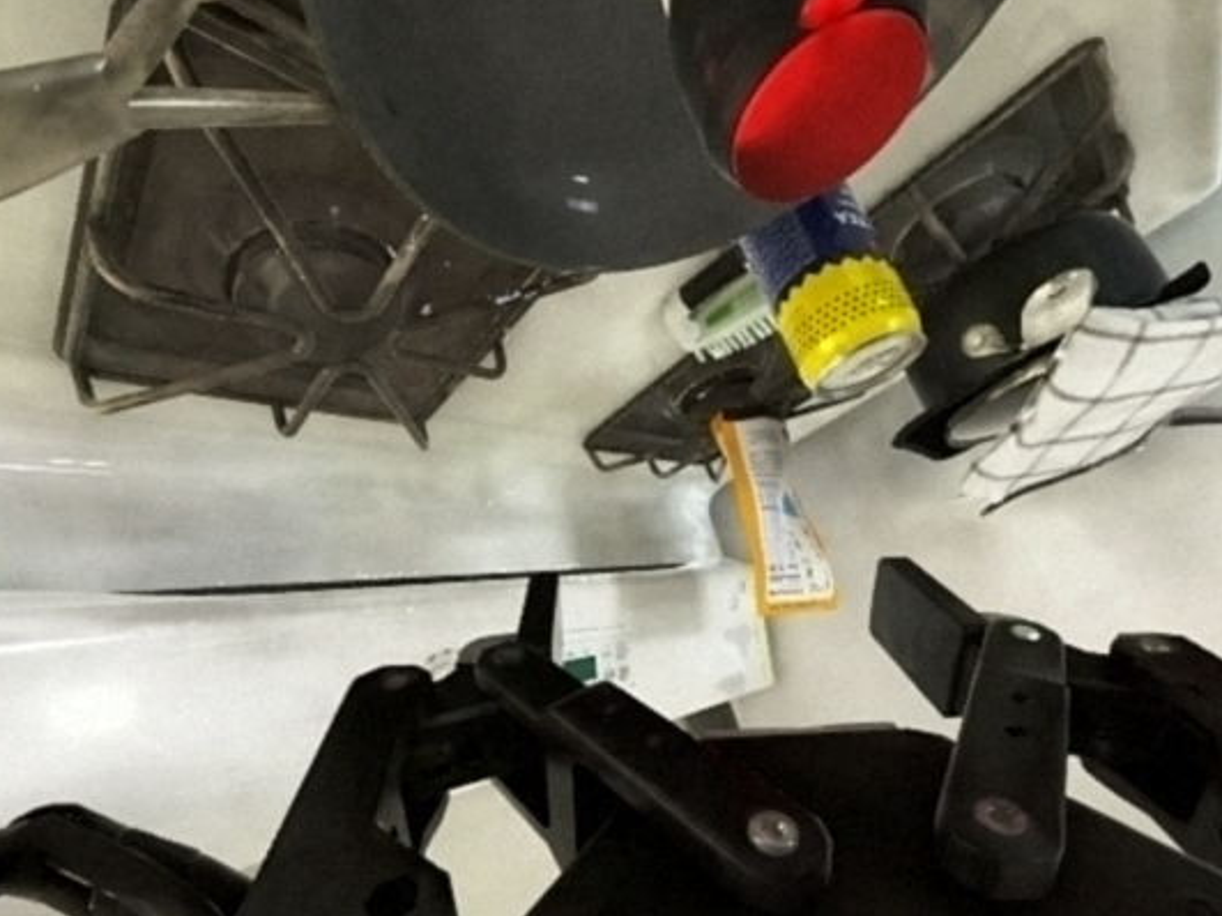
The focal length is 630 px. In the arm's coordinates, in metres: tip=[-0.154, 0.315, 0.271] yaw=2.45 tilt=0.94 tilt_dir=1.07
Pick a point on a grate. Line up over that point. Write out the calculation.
Grate: pixel (157, 392)
Going straight down, the gripper lands at: (523, 89)
Error right in the image ≈ -0.206 m
Error up in the image ≈ -0.126 m
Image right, in the arm's axes = (cos(yaw), sin(yaw)) = (cos(2.45), sin(2.45)) = (-0.770, 0.638)
Image up, in the arm's axes = (-sin(yaw), cos(yaw)) = (-0.638, -0.770)
Move = error right × image right + error up × image up = -0.206 × (-0.770, 0.638) + (-0.126) × (-0.638, -0.770) = (0.239, -0.034) m
New position = tip + move = (-0.154, 0.315) + (0.239, -0.034) = (0.085, 0.281) m
Length of the move = √(0.239² + (-0.034)²) = 0.241 m
Lined up before moving (within 0.02 m)? 0.241 ≥ 0.02, so no
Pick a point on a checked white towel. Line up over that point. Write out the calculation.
Checked white towel: pixel (1112, 394)
Going straight down, the gripper lands at: (523, 89)
Error right in the image ≈ 0.321 m
Error up in the image ≈ -0.177 m
Image right, in the arm's axes = (cos(yaw), sin(yaw)) = (cos(2.45), sin(2.45)) = (-0.770, 0.638)
Image up, in the arm's axes = (-sin(yaw), cos(yaw)) = (-0.638, -0.770)
Move = error right × image right + error up × image up = 0.321 × (-0.770, 0.638) + (-0.177) × (-0.638, -0.770) = (-0.134, 0.341) m
New position = tip + move = (-0.154, 0.315) + (-0.134, 0.341) = (-0.288, 0.656) m
Length of the move = √((-0.134)² + 0.341²) = 0.366 m
Lined up before moving (within 0.02 m)? 0.366 ≥ 0.02, so no
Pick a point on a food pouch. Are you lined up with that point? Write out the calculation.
Food pouch: pixel (765, 454)
Going straight down, the gripper lands at: (523, 89)
Error right in the image ≈ 0.169 m
Error up in the image ≈ -0.338 m
Image right, in the arm's axes = (cos(yaw), sin(yaw)) = (cos(2.45), sin(2.45)) = (-0.770, 0.638)
Image up, in the arm's axes = (-sin(yaw), cos(yaw)) = (-0.638, -0.770)
Move = error right × image right + error up × image up = 0.169 × (-0.770, 0.638) + (-0.338) × (-0.638, -0.770) = (0.086, 0.368) m
New position = tip + move = (-0.154, 0.315) + (0.086, 0.368) = (-0.068, 0.683) m
Length of the move = √(0.086² + 0.368²) = 0.378 m
Lined up (within 0.02 m)? 0.378 ≥ 0.02, so no
